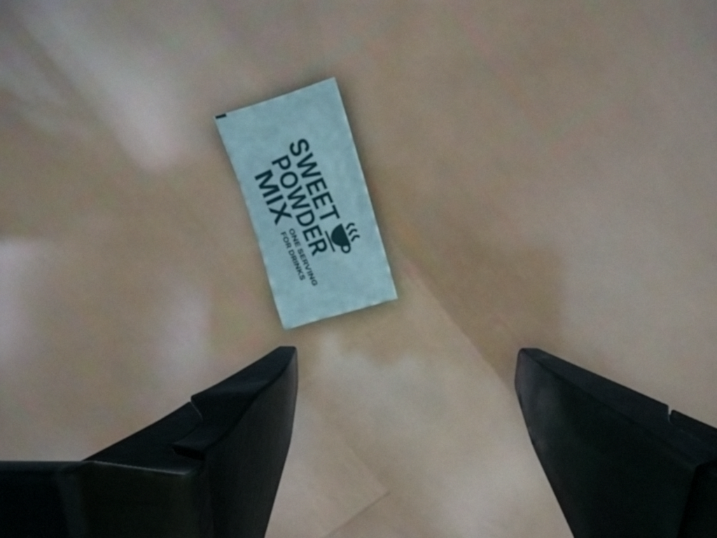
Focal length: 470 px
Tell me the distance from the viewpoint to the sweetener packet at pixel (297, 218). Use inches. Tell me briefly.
4.9 in, roughly.

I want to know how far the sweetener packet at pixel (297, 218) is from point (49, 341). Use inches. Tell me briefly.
Best guess: 3.2 in.

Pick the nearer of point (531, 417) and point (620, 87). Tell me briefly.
It looks like point (531, 417) is nearer.

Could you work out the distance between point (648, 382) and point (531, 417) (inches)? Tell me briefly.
Somewhere around 2.4 in.

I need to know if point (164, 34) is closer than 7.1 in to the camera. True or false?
True

